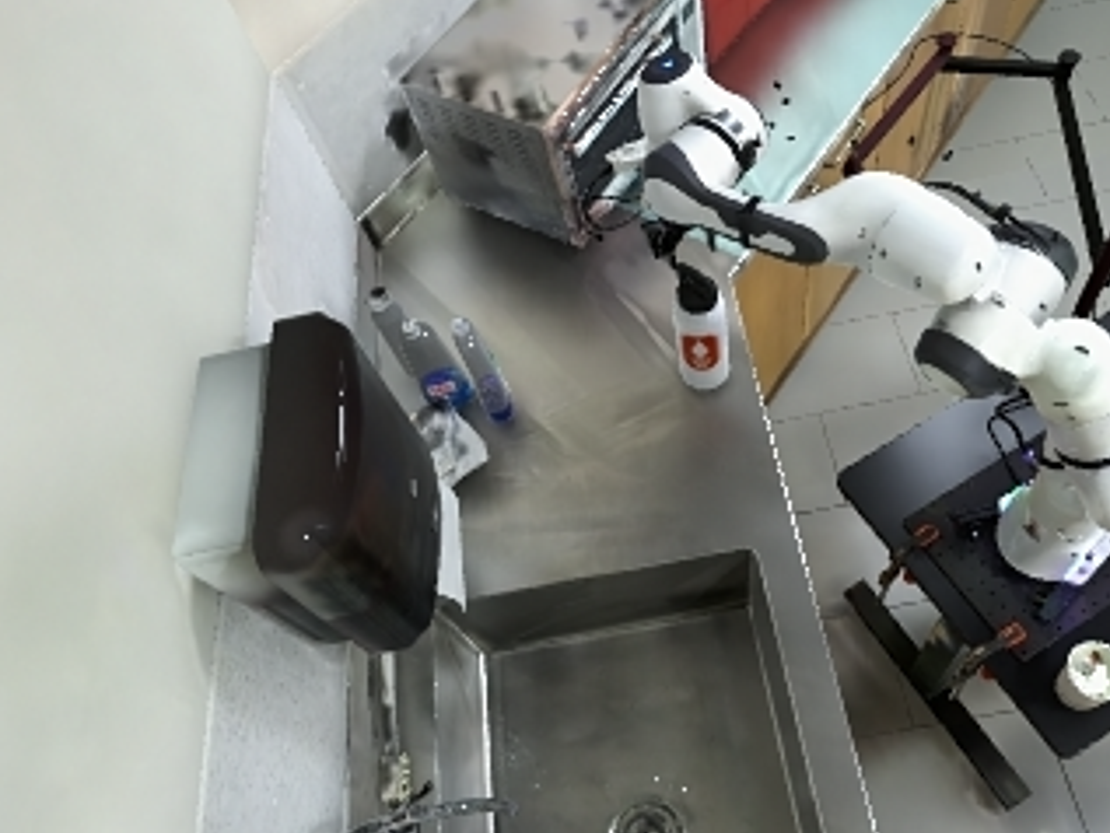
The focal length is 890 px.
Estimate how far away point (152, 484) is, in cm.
97.5
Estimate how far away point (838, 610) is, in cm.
229.7
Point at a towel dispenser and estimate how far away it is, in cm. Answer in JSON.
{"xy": [330, 460], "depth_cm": 100.7}
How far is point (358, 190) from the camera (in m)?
1.842
